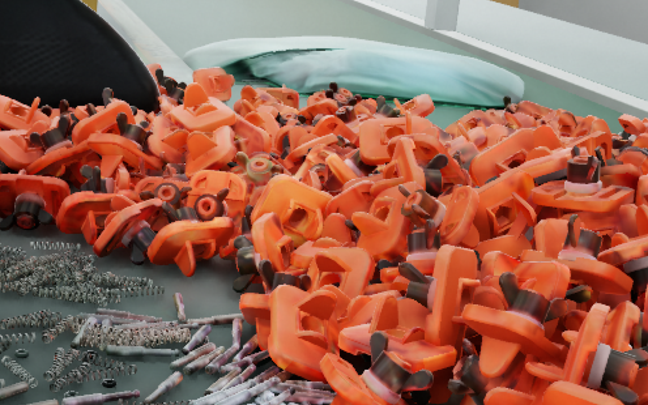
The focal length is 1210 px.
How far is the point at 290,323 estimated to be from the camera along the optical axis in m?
0.413

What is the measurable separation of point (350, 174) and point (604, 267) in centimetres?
18.8

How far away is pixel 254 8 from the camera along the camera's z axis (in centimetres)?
177.3

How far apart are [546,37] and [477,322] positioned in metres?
1.361

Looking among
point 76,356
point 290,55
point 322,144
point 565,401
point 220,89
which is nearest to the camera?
point 565,401

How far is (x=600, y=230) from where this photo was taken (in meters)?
0.460

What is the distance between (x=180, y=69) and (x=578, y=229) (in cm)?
69.1

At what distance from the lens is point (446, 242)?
1.486ft

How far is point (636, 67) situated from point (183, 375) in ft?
3.714

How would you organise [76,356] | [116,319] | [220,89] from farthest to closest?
[220,89]
[116,319]
[76,356]

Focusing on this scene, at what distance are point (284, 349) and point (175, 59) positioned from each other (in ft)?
2.468

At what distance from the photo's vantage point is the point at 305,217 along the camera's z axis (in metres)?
0.519

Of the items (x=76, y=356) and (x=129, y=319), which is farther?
(x=129, y=319)

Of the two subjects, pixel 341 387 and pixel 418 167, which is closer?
pixel 341 387

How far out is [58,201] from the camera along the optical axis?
0.561 meters

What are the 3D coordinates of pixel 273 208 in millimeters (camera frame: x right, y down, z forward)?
(-21, 2, 510)

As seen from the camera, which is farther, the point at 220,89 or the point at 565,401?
the point at 220,89

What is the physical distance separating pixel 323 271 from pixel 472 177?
9.1cm

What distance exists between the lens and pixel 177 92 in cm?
81.4

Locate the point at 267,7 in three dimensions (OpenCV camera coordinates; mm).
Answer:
(-85, -293, 1812)

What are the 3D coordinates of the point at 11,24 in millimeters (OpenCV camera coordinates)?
(-192, -110, 742)

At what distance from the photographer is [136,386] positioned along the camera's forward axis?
1.312ft

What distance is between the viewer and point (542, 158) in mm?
489
